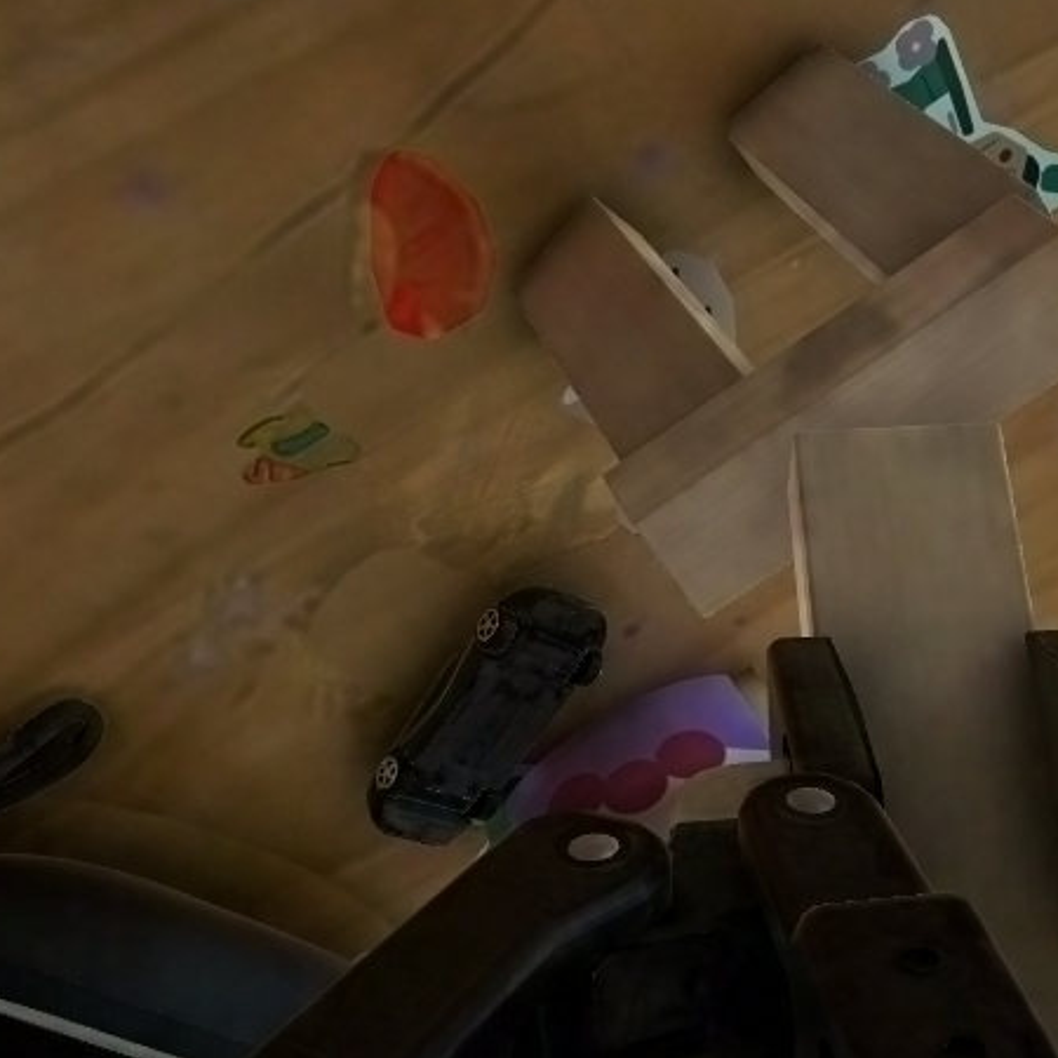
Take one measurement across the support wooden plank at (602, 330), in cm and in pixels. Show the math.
Physical size ≈ 2.7 cm
Edge pixels: (556, 362), (679, 278)
Size in the image = √((679 - 556)² + (362 - 278)²) = 149 px
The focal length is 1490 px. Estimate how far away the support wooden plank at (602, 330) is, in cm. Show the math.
Distance from the camera = focal length × physical size / size in the image = 1490 × 2.7 / 149 = 27.0 cm
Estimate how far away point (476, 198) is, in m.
0.28
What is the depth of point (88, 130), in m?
0.25
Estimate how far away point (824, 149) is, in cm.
26.4
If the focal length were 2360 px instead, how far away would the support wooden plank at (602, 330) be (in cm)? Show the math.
Distance from the camera = focal length × physical size / size in the image = 2360 × 2.7 / 149 = 42.8 cm
